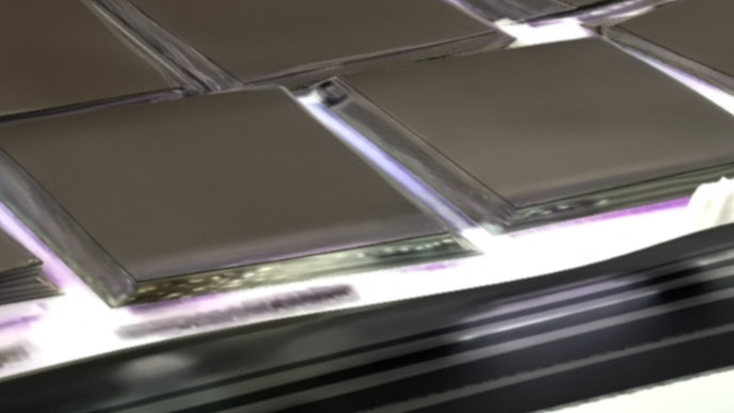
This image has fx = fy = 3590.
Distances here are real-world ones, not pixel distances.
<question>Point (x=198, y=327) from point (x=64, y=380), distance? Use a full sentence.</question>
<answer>Point (x=64, y=380) lies at a distance from point (x=198, y=327) of about 0.15 metres.</answer>
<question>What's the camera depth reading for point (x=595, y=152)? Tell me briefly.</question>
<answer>Point (x=595, y=152) lies at roughly 2.14 metres from the camera.</answer>
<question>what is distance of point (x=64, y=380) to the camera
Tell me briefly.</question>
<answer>The distance between the lens and point (x=64, y=380) is 1.77 metres.</answer>
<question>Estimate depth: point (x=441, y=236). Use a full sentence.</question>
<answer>The estimated depth of point (x=441, y=236) from the camera is 2.02 metres.</answer>
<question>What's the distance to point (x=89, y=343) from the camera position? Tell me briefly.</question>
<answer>The distance between the lens and point (x=89, y=343) is 1.89 metres.</answer>
